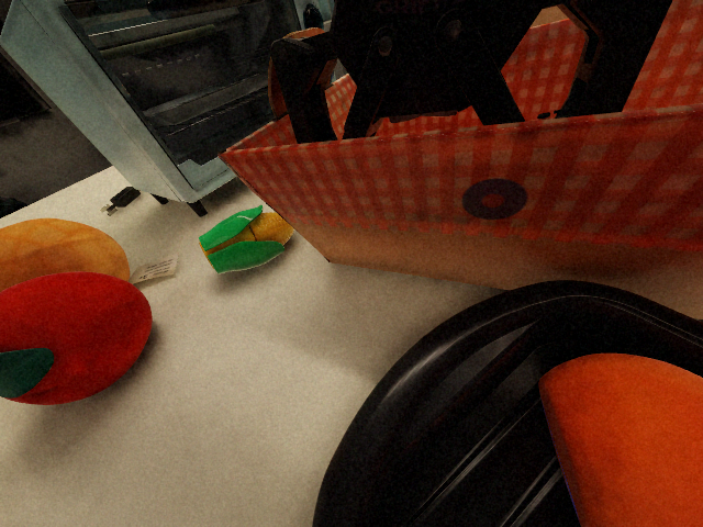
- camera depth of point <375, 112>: 11.3 centimeters
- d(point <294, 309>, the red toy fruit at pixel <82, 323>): 11.7 centimeters
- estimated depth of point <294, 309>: 17.2 centimeters
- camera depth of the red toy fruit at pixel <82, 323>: 13.7 centimeters
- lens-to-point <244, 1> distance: 24.4 centimeters
